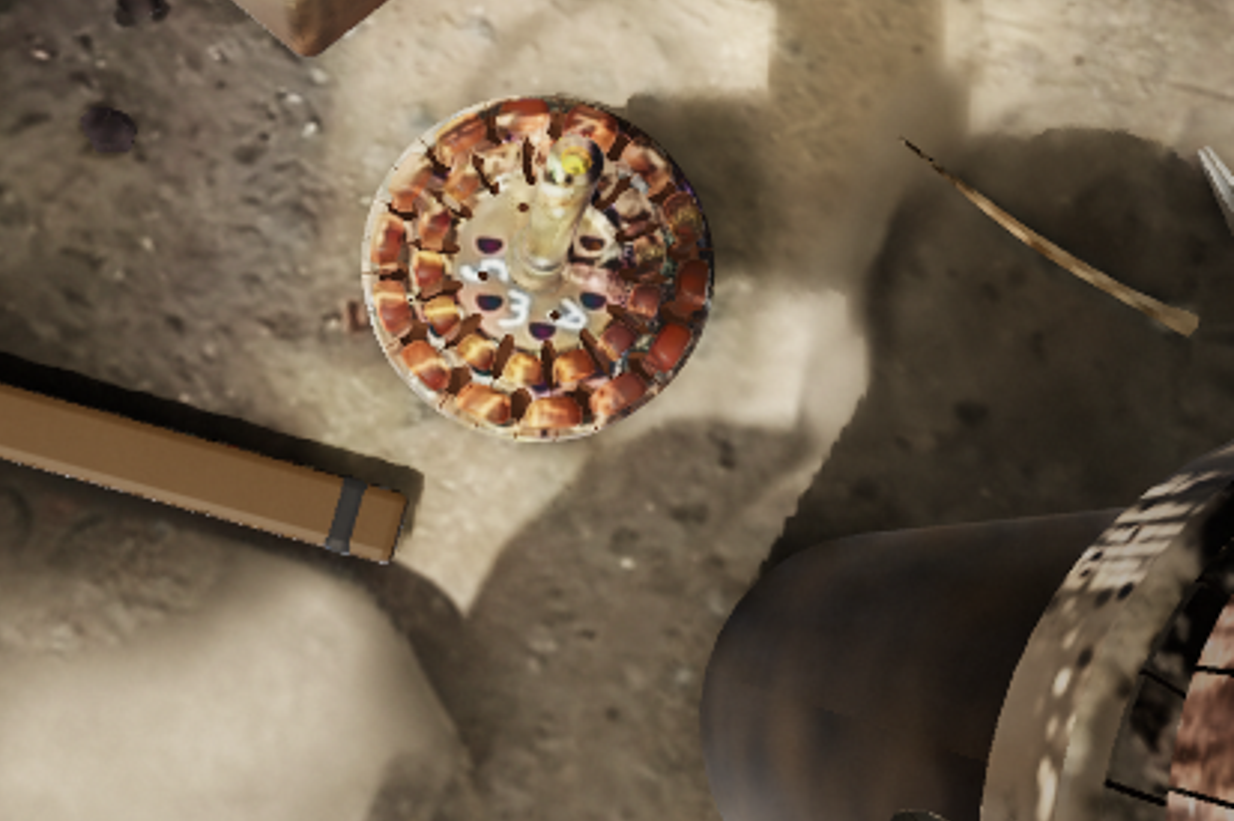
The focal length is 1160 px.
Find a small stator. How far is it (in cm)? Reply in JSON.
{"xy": [476, 288], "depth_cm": 43.5}
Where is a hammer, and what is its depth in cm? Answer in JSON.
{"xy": [141, 458], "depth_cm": 41.1}
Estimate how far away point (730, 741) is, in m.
0.379
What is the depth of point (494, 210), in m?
0.441
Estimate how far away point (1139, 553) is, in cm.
17.7
